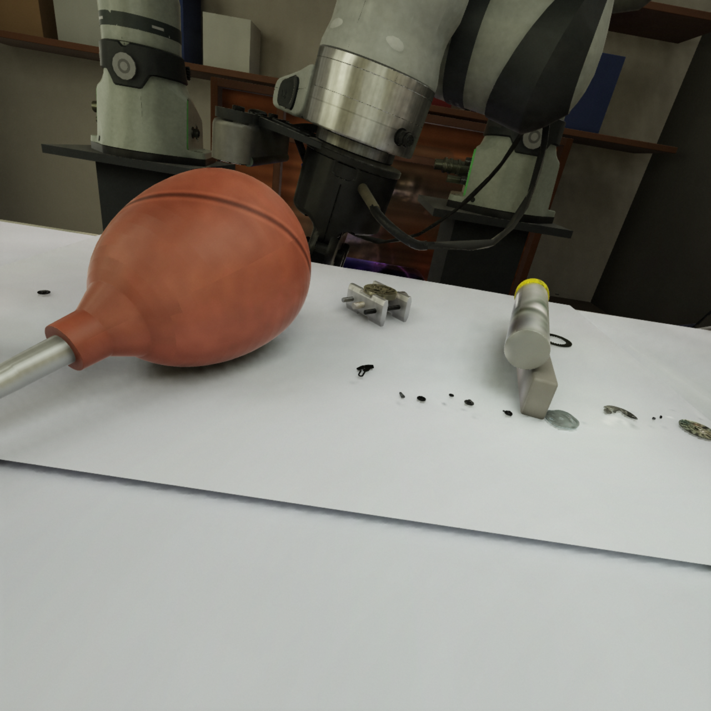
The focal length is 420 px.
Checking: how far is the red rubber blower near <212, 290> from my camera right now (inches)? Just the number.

4.4

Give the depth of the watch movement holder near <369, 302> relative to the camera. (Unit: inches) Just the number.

7.8

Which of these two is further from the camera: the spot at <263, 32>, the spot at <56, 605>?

spot at <263, 32>

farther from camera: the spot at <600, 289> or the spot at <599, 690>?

spot at <600, 289>

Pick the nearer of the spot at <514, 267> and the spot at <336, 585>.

spot at <336, 585>

